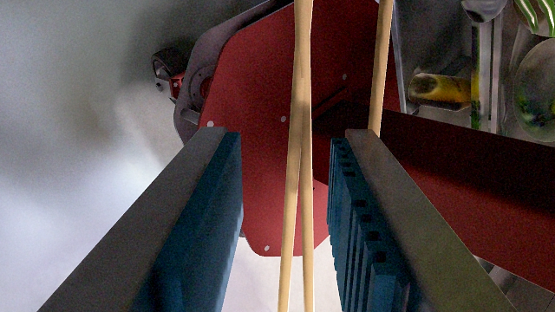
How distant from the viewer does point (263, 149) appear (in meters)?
0.70

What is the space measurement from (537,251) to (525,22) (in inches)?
20.96

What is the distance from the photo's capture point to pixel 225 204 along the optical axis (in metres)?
0.06

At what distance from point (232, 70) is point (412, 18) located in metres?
0.63

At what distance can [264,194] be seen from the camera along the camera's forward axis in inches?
28.75

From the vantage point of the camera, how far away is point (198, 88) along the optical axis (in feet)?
2.20

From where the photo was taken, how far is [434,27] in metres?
1.08

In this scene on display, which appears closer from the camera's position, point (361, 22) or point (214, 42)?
point (214, 42)

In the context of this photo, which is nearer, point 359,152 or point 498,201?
point 359,152

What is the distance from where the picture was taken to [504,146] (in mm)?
526

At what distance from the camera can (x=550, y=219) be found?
419mm

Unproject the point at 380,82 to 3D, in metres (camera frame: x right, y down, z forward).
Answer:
(0.025, -0.018, 0.091)

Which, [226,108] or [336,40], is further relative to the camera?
[336,40]

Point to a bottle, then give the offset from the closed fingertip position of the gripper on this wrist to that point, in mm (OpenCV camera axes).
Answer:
[452,87], offset (458, -186, 890)

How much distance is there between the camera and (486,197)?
470 millimetres

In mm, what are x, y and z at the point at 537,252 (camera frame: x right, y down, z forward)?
(319, 119, 454)

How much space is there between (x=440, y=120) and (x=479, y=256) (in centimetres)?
97.2

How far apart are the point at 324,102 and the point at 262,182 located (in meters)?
0.20
